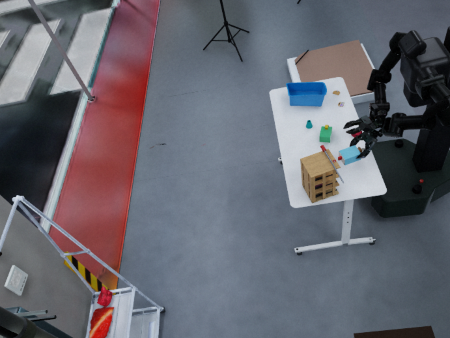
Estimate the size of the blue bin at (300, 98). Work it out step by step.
True size ≈ 28.6 cm
Edge pixels: (287, 94), (326, 94)
Size in the image = 326 − 287 = 39 px
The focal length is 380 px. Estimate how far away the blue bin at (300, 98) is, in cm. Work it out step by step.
Depth = focal length × true size ÷ size in the image = 380 × 28.6 ÷ 39 = 278.7 cm
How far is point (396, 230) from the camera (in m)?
3.039
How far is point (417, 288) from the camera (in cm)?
273.8
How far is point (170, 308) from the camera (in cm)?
301.4
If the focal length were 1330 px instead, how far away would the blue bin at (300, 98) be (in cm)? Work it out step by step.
Depth = focal length × true size ÷ size in the image = 1330 × 28.6 ÷ 39 = 975.3 cm
